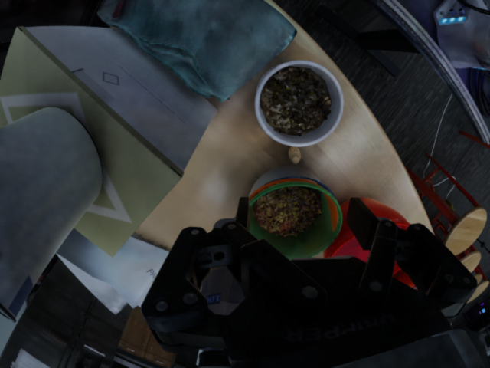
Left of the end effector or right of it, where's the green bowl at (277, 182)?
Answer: left
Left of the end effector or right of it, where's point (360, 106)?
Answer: right
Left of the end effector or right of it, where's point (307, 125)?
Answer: right
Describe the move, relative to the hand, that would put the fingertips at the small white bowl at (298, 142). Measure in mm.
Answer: right 7, up 34, forward 59
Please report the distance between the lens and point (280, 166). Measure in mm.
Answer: 282
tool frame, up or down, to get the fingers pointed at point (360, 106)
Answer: up
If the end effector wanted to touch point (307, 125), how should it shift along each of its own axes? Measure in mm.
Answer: right 16, up 51, forward 66
